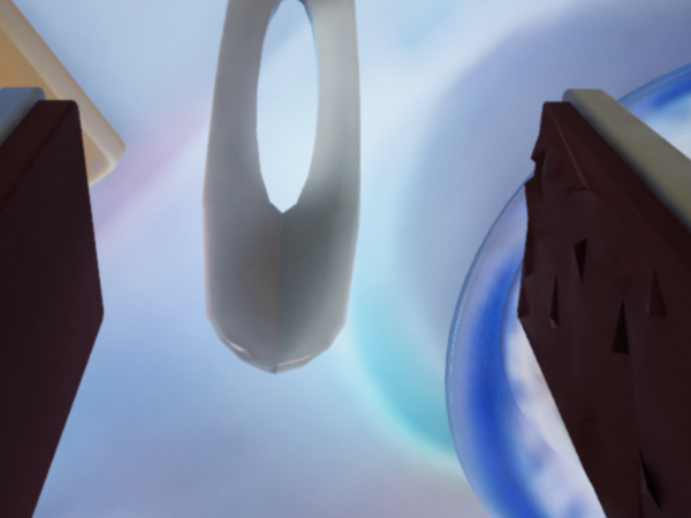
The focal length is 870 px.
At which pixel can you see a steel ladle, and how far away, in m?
[273,324], 0.078 m

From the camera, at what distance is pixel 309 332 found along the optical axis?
79 millimetres

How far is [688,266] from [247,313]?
0.042 meters

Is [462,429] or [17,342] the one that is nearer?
[17,342]

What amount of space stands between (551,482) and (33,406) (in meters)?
0.243

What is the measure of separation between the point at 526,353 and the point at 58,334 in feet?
0.675

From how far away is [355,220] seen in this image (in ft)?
0.283

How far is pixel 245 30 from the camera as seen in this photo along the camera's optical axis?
0.096 m

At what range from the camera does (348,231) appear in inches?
3.35

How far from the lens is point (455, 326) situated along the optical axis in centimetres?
23.3

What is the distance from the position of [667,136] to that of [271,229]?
0.196 meters

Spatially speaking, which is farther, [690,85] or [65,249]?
[690,85]

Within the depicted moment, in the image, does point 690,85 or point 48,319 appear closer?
point 48,319

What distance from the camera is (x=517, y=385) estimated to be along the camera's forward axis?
0.266 m

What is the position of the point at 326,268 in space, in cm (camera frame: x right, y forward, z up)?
(-0.2, 8.2, -0.1)

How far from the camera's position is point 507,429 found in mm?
269

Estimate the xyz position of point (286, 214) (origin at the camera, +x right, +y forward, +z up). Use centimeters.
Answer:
(-0.6, 8.5, 0.4)

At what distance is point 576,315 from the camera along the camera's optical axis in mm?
65
